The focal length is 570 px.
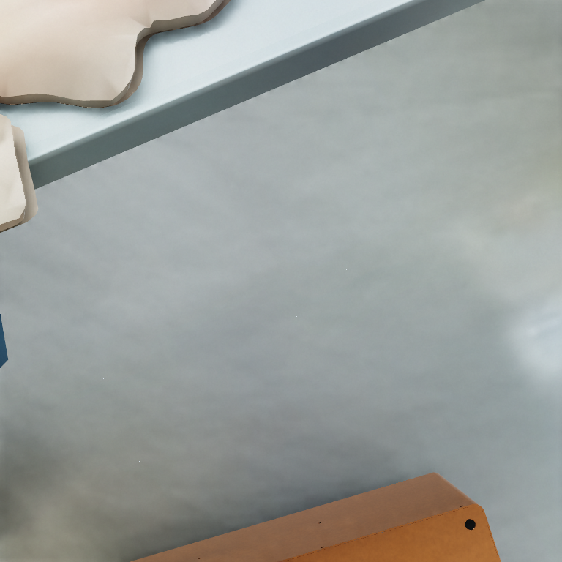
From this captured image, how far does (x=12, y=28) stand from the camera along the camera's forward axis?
0.607 ft

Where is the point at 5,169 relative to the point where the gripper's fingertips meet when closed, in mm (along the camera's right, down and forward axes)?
(-91, -38, 104)

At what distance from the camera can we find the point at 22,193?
17.9 centimetres

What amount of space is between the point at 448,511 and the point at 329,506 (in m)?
0.23

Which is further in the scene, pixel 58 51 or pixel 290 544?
pixel 290 544

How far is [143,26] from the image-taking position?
0.19m

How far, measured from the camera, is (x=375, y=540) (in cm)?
67.1

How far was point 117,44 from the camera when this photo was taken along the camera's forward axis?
18.4cm

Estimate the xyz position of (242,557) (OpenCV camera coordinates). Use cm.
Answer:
(-4.9, 35.1, 72.5)

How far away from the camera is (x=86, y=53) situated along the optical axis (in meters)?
0.18

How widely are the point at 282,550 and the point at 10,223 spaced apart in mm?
637

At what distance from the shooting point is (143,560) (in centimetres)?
85.7

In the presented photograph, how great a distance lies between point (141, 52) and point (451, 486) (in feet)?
2.41

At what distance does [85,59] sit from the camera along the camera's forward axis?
182mm

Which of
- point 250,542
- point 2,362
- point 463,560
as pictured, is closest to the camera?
point 2,362

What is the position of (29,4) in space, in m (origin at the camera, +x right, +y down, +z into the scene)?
(-0.082, -0.090, 0.187)

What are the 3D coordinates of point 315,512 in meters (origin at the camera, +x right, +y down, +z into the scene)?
(0.050, 0.341, 0.842)

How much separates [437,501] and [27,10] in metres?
0.71

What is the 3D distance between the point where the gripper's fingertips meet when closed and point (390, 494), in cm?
82.0

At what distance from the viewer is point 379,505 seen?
782mm

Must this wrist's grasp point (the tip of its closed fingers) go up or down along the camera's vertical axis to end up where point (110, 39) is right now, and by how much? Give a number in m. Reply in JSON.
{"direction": "up", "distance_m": 0.081}

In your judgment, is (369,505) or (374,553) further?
(369,505)

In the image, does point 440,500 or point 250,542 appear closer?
point 440,500

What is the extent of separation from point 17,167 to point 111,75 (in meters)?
0.04

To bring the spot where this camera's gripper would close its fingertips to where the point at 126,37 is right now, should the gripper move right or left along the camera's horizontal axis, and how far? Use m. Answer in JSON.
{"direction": "left", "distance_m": 0.055}

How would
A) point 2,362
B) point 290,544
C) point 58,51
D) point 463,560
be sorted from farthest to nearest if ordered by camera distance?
point 290,544 > point 463,560 > point 58,51 > point 2,362

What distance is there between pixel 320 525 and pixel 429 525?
0.524 ft
